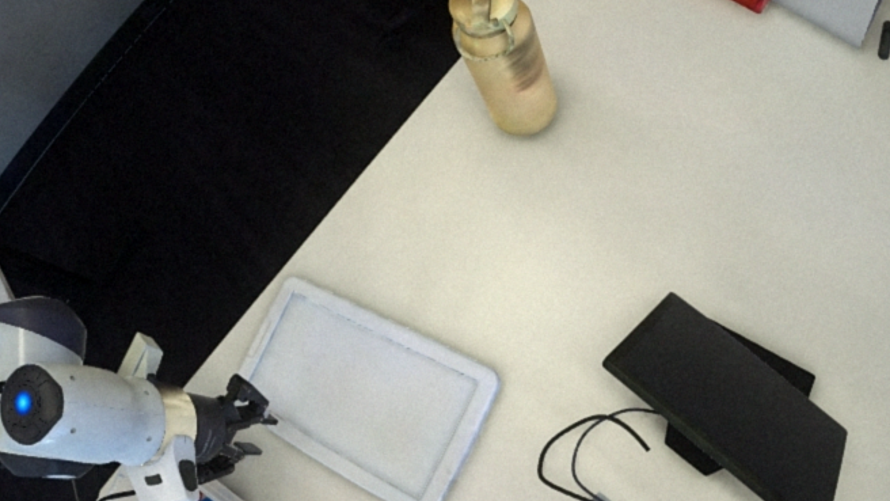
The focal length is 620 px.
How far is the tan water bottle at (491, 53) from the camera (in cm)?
69.8
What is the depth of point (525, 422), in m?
0.652
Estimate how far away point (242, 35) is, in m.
2.266
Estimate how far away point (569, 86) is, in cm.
80.5
